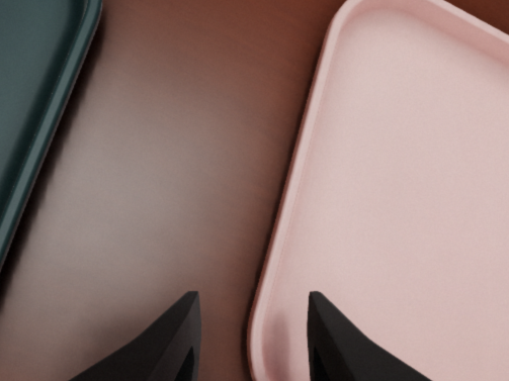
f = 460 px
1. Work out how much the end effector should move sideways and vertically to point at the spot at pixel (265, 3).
right by 0.4cm, up by 6.9cm
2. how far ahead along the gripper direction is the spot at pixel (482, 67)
10.6cm
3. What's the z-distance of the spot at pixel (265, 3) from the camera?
17.1cm
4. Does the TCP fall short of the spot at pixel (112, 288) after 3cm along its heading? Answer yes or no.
no
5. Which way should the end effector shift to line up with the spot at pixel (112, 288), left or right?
left
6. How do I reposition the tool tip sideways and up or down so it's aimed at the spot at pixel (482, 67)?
right by 9.7cm, up by 4.4cm
